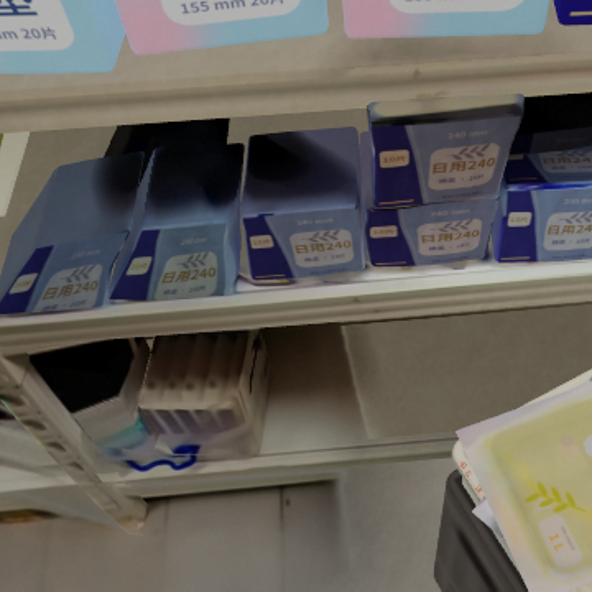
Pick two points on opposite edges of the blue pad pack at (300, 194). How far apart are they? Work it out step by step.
Real size ≈ 15.4 cm
Edge pixels: (297, 131), (306, 277)
Size in the image = √((306 - 297)² + (277 - 131)²) = 146 px
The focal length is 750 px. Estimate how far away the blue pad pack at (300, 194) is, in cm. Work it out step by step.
Distance from the camera = focal length · real size / size in the image = 750 · 15.4 / 146 = 79.1 cm
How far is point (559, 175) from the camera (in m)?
0.740
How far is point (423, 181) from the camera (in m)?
0.695
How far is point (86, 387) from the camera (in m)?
0.984
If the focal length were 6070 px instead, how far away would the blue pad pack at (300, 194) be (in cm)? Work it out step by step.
Distance from the camera = focal length · real size / size in the image = 6070 · 15.4 / 146 = 640.3 cm
